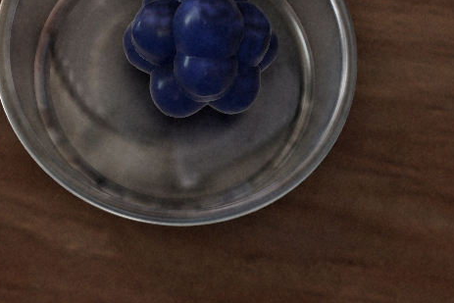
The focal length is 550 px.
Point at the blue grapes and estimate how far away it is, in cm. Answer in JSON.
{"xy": [188, 28], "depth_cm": 14.4}
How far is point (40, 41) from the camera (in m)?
0.173
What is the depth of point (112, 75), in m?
0.174
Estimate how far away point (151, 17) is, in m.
0.151
